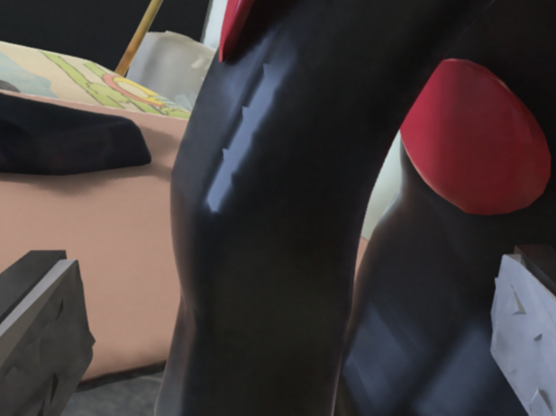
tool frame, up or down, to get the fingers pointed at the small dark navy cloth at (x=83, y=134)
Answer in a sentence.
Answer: For pointing at the small dark navy cloth at (x=83, y=134), the required vertical shift in the gripper's own frame is down.
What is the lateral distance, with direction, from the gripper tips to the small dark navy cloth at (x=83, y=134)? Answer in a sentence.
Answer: The left-right offset of the small dark navy cloth at (x=83, y=134) with respect to the end effector is 12.8 centimeters left.
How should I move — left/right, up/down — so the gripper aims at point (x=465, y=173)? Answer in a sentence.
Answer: Along its own axes, the gripper should go toward point (x=465, y=173) by 3.2 centimeters right and 0.9 centimeters up.
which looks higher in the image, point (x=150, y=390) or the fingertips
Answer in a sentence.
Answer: In the image, the fingertips appear higher than point (x=150, y=390).
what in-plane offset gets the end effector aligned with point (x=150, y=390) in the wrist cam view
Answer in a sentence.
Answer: In the plane perpendicular to the gripper's axis, the tool must move to align with point (x=150, y=390) by 5.0 centimeters left and 8.6 centimeters down.
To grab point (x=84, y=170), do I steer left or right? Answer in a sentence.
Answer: Point (x=84, y=170) lies to the gripper's left.
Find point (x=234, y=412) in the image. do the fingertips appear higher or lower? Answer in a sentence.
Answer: In the image, the fingertips appear higher than point (x=234, y=412).
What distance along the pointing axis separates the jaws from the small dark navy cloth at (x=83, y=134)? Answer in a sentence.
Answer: Moving straight along its axis, the tool tip reaches the level of the small dark navy cloth at (x=83, y=134) after 26.1 centimeters.
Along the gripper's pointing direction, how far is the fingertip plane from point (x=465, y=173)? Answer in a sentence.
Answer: Along the tool axis, point (x=465, y=173) sits beyond the tool tip by 3.1 centimeters.
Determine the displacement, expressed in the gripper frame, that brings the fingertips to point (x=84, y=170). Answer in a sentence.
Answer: Using the gripper's own axes, the move from the fingertips to point (x=84, y=170) is 13.2 centimeters left, 5.4 centimeters down and 26.4 centimeters forward.
